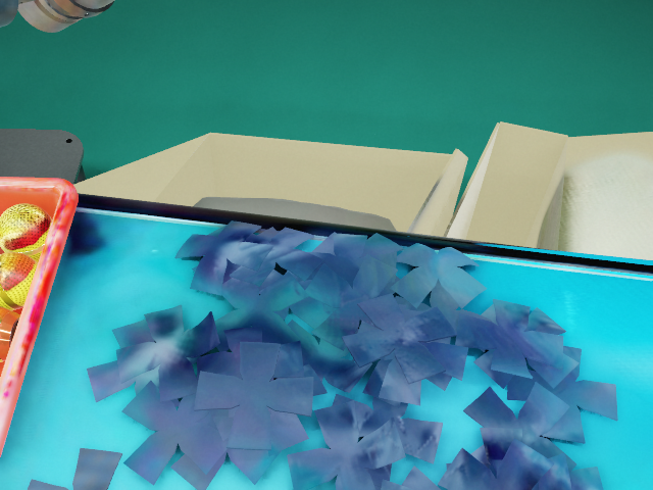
Q1. What's the depth to point [589, 107]? Report lengths in metres.
A1. 2.07 m from the camera.

Q2. I need to know: is point [576, 139] over 0.5 m from the camera?
A2. Yes.

Q3. Could you estimate how far point [199, 305] is from the camera? Report lengths in metres.
A3. Around 0.72 m.

Q4. As seen in the photo, which lies farther from the camera: point [517, 87] or point [481, 425]?
A4. Point [517, 87], by depth.

Q5. How far is point [541, 140] from where the picture was taken? Report lengths in metres.
A5. Roughly 1.30 m from the viewpoint.

Q6. Find the depth of point [220, 20]. Report lengths in metres.
A6. Looks like 2.27 m.

Q7. Measure the straight-line distance from point [517, 87] to point [576, 139]. Report lengths in metres.
A7. Close to 0.90 m.

